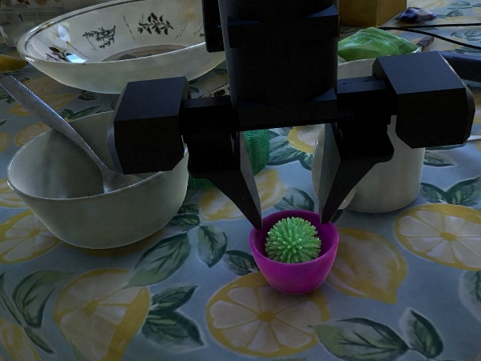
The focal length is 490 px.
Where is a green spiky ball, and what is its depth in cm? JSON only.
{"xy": [297, 248], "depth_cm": 32.6}
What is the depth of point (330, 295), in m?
0.324
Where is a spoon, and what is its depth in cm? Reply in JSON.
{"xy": [31, 99], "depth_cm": 45.0}
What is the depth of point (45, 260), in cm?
38.4
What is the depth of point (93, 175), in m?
0.453
